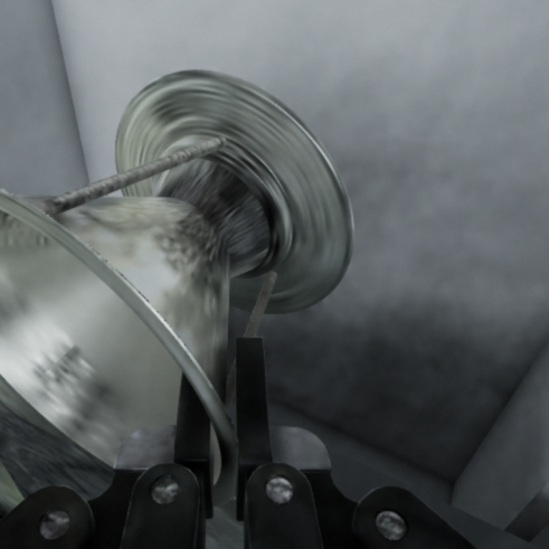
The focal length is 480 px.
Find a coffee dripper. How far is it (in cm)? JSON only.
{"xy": [105, 321], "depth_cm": 17.0}
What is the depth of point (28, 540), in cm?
7.9
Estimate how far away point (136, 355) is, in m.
0.168
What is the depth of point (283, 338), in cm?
39.5
